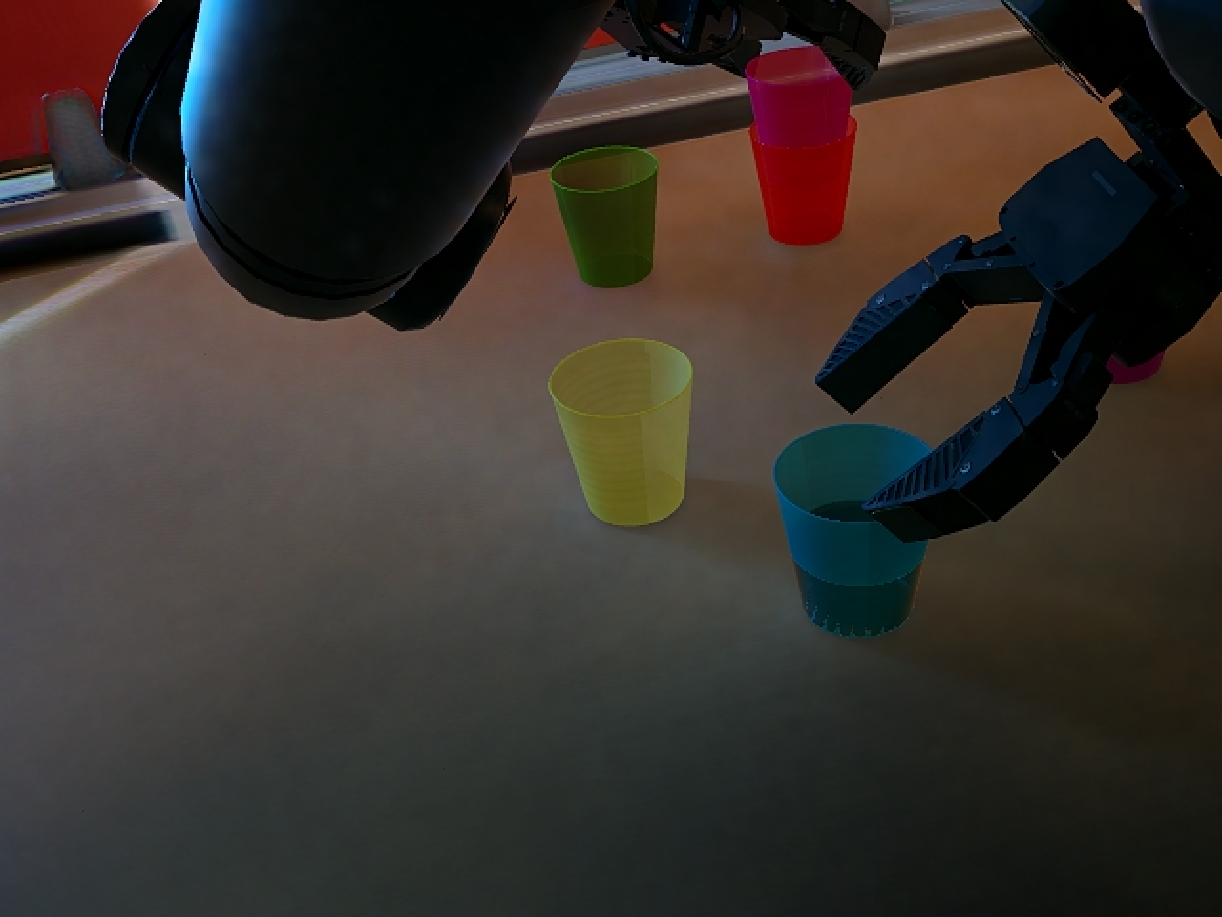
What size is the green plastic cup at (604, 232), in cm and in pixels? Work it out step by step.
True span ~ 10.4 cm
Opposite edges: (604, 147), (604, 288)
Apparent span = 288 - 147 = 141 px
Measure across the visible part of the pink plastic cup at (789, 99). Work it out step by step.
True span ~ 6.7 cm
Opposite edges: (752, 107), (849, 87)
Apparent span = sqrt((849 - 752)**2 + (107 - 87)**2) = 99 px
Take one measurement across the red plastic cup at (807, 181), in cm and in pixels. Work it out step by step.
True span ~ 6.3 cm
Opposite edges: (760, 185), (849, 178)
Apparent span = sqrt((849 - 760)**2 + (185 - 178)**2) = 89 px
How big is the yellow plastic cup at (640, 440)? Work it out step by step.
True span ~ 10.1 cm
Opposite edges: (608, 342), (666, 515)
Apparent span = sqrt((666 - 608)**2 + (515 - 342)**2) = 182 px
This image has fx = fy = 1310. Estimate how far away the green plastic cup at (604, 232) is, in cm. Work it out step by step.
Depth = focal length * true span / apparent span = 1310 * 10.4 / 141 = 96.6 cm
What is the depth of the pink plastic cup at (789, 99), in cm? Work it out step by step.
Depth = focal length * true span / apparent span = 1310 * 6.7 / 99 = 88.7 cm
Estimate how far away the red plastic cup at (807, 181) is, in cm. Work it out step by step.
Depth = focal length * true span / apparent span = 1310 * 6.3 / 89 = 92.7 cm
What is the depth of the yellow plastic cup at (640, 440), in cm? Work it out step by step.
Depth = focal length * true span / apparent span = 1310 * 10.1 / 182 = 72.7 cm
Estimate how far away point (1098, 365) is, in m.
0.51
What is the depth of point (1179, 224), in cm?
49.9
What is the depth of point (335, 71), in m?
0.27
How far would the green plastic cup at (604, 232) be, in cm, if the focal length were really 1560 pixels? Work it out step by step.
Depth = focal length * true span / apparent span = 1560 * 10.4 / 141 = 115.1 cm
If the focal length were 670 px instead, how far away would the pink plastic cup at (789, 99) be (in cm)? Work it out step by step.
Depth = focal length * true span / apparent span = 670 * 6.7 / 99 = 45.3 cm
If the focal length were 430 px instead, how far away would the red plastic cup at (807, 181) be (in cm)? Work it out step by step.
Depth = focal length * true span / apparent span = 430 * 6.3 / 89 = 30.4 cm
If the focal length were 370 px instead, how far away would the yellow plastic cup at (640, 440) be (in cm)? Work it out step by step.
Depth = focal length * true span / apparent span = 370 * 10.1 / 182 = 20.5 cm
